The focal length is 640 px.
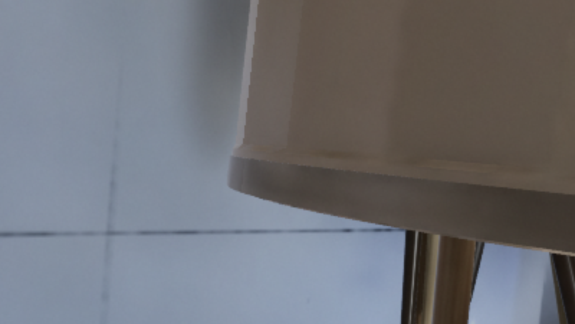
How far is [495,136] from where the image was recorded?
2.92 inches

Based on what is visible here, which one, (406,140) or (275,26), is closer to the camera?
(406,140)

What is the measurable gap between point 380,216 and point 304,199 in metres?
0.014

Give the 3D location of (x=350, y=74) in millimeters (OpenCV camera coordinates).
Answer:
(8, -12, 88)

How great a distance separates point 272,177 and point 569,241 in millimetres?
44

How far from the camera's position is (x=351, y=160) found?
3.36 inches

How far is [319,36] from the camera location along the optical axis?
9.4 centimetres

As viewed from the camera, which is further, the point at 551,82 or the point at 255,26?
the point at 255,26

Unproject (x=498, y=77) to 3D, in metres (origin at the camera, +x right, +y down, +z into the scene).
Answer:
(0.024, -0.009, 0.074)

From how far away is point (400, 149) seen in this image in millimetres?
81

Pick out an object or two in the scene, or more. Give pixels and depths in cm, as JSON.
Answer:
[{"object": "black chopstick", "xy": [408, 323], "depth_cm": 21.9}]

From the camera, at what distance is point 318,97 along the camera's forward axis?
9.3cm

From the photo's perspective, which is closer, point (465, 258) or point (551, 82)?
point (551, 82)

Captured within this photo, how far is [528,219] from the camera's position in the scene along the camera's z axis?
0.232 ft

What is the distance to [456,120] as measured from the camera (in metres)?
0.077

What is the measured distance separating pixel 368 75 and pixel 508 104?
19mm

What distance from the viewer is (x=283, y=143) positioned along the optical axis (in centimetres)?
9.9

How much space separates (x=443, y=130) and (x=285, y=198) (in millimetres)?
27
